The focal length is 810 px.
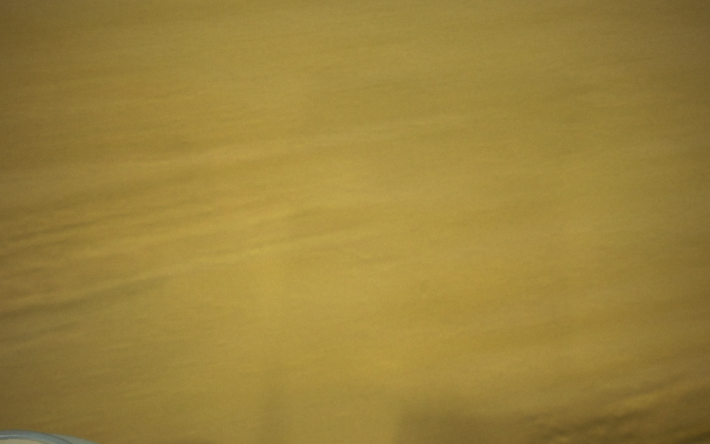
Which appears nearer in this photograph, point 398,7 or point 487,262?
point 487,262

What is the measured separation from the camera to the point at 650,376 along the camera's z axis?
0.237 meters

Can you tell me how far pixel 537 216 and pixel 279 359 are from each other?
0.098m

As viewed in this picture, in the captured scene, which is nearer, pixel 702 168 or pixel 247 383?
pixel 247 383

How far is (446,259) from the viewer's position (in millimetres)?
258

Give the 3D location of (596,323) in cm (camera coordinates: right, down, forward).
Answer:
(7.4, 3.1, 24.6)

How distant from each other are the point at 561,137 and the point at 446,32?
65 millimetres

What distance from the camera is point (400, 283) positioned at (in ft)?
0.830

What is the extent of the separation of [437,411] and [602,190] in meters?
0.099

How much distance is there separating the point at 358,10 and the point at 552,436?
18.2 centimetres

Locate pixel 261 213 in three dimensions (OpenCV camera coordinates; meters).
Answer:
(-0.031, -0.003, 0.267)

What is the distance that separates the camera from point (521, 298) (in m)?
0.250

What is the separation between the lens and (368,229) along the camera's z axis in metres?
0.264

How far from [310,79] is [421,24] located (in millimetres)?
53

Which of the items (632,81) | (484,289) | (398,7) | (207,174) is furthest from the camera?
(398,7)

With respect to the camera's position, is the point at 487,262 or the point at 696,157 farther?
the point at 696,157

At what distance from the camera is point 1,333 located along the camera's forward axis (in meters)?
0.242

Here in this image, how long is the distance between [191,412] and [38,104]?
0.134 meters

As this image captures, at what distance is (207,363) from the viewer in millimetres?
237

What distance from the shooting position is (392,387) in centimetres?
23.4

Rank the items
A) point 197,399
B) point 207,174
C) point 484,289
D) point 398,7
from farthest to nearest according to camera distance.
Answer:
point 398,7 > point 207,174 > point 484,289 > point 197,399

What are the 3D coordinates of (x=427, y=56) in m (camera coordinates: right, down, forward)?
(0.028, -0.063, 0.309)

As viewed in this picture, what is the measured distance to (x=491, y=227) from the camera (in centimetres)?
26.5
